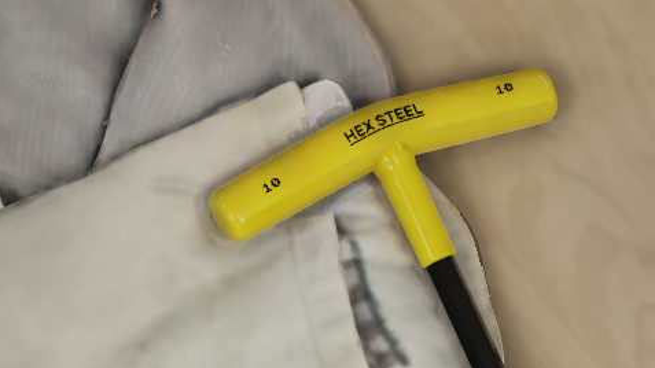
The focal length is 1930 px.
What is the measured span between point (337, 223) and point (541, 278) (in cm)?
7.7

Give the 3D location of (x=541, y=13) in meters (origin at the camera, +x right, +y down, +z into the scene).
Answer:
(0.078, -0.062, 0.705)

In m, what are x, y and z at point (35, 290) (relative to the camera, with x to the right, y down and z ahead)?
(-0.097, 0.035, 0.641)

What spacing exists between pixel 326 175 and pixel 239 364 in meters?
0.070

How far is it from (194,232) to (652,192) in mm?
165

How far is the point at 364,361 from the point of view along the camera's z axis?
25.16 inches

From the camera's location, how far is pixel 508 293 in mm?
681

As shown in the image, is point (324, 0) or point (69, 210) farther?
point (324, 0)

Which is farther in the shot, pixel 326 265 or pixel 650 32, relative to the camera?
pixel 650 32

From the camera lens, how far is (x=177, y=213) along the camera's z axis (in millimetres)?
652

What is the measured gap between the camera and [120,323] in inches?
25.50

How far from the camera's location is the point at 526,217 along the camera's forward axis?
2.254 feet

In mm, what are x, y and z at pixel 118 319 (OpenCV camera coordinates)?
(-70, 45, 648)

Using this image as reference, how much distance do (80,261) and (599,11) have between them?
0.211 metres

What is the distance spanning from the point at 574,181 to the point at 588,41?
2.08 inches

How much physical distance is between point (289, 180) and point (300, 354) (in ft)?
0.193

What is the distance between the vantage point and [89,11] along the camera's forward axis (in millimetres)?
680

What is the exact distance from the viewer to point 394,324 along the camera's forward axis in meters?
0.655

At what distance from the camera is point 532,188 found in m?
0.689

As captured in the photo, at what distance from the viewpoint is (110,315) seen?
0.647 m
